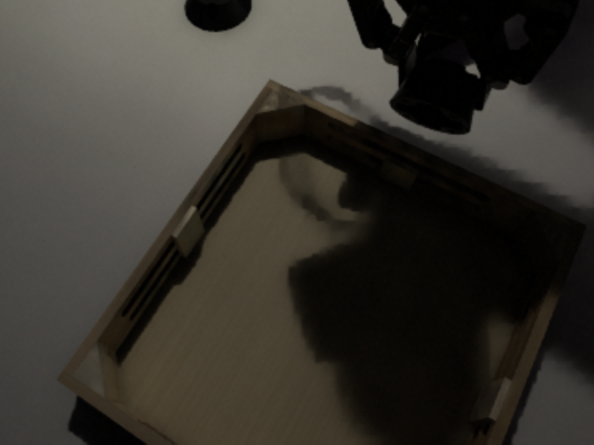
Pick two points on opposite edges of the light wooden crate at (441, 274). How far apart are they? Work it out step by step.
True size ~ 28.2 cm
Edge pixels: (157, 237), (516, 403)
Size in the image = sqrt((516 - 157)**2 + (403 - 237)**2) = 396 px
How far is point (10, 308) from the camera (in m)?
0.488
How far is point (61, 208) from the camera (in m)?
0.526
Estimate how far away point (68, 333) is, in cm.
47.5
